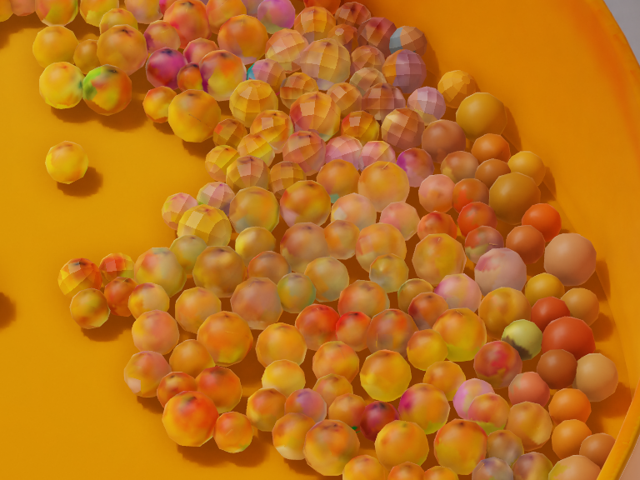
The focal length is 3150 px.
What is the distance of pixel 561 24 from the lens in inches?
22.05

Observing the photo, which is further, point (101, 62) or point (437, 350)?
point (101, 62)

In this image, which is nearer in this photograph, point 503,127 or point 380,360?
point 380,360

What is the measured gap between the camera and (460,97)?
594 millimetres

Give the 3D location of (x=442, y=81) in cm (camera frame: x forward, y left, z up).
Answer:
(59.5, -2.3, 3.0)

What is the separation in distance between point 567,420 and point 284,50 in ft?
0.341

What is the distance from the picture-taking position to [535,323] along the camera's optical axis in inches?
21.85

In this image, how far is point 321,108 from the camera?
1.932ft

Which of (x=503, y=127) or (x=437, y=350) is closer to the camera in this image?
(x=437, y=350)

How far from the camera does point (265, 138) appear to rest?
0.588 m

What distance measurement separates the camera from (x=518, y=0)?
0.572 m

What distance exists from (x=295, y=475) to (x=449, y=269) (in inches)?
1.91

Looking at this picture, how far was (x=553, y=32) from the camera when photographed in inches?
22.20

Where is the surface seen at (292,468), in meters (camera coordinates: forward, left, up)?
(0.546, 0.005, -0.040)

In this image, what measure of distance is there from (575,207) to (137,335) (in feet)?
0.276

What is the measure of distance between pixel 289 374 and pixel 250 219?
0.037 meters

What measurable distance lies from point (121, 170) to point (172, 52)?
0.085 ft

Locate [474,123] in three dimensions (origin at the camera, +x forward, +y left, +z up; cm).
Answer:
(58.5, -2.9, 2.2)

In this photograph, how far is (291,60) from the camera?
1.977 ft

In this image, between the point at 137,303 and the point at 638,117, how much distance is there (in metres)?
0.097

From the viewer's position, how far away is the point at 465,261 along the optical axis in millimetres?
567
